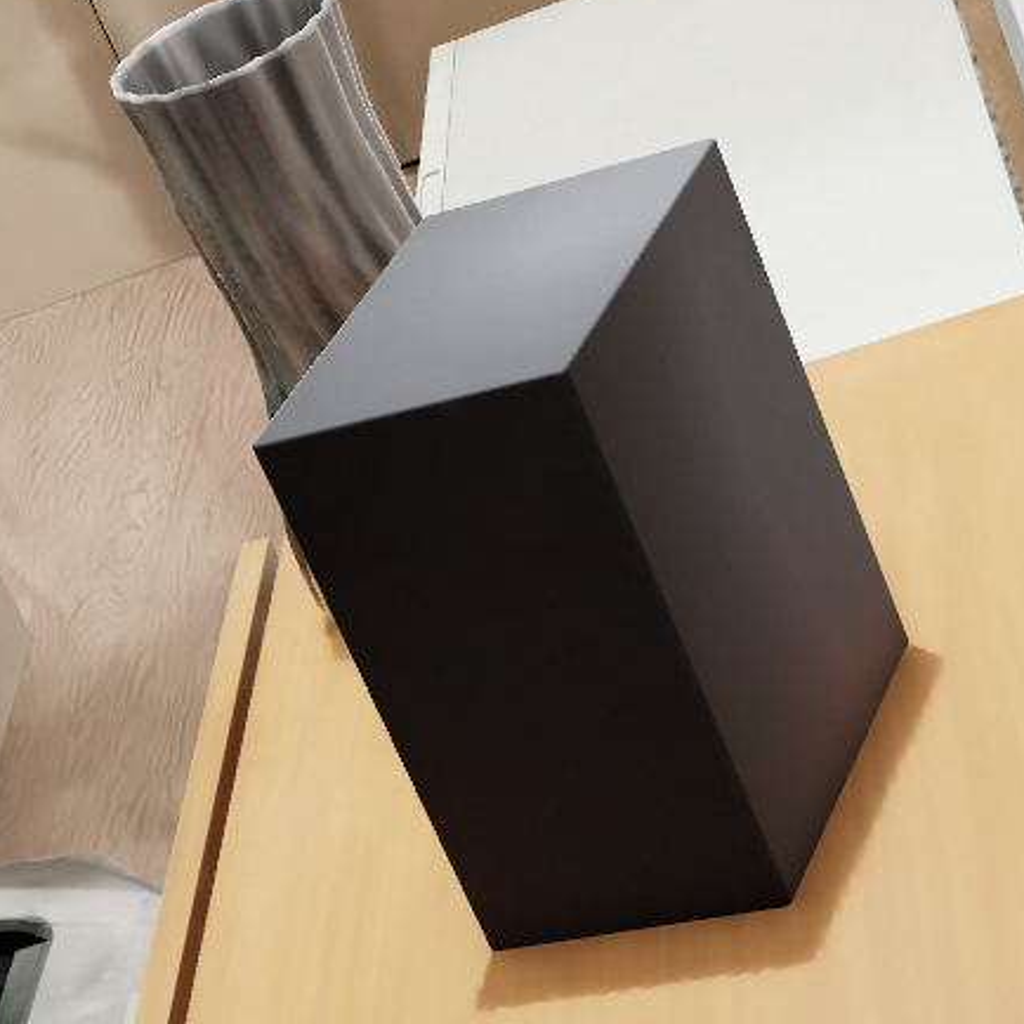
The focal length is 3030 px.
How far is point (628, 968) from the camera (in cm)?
90.5
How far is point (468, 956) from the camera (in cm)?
94.4
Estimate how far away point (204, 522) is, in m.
2.960
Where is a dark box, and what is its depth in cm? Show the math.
Location: (520, 376)
Opposite edges: (452, 210), (724, 915)
Apparent size = sqrt((724 - 452)**2 + (915 - 210)**2) = 756 px
Actual size ~ 22.8 cm
Distance = focal length * actual size / apparent size = 3030 * 22.8 / 756 = 91.4 cm
